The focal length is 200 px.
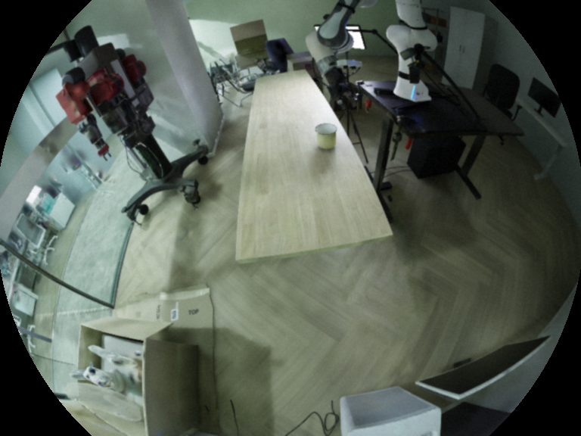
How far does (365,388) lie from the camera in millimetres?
803

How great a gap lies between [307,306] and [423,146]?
1486 mm

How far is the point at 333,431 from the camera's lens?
66.9 centimetres

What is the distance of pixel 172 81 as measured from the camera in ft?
4.540

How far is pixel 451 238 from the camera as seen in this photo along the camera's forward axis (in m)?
1.200

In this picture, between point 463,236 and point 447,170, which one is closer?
point 463,236

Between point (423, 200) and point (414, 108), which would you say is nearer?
point (414, 108)

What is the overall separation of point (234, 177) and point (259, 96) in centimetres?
82.6

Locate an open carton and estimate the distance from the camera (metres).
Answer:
[156, 396], 0.553 metres

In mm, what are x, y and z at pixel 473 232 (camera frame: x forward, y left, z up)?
(1176, -1483, -114)

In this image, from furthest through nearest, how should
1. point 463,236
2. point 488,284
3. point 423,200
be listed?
1. point 423,200
2. point 463,236
3. point 488,284

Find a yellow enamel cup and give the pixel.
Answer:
(327, 138)

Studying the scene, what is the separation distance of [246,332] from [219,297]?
0.311 meters

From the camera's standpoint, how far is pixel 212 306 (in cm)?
122.0

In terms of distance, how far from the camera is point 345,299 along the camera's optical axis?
1136mm

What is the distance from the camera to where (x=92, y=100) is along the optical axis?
73.0 cm

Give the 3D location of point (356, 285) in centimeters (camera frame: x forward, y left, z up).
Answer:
(117.0, -41.1, -42.1)

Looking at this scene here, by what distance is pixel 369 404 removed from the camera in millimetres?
593

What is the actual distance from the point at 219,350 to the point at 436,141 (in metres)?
2.232
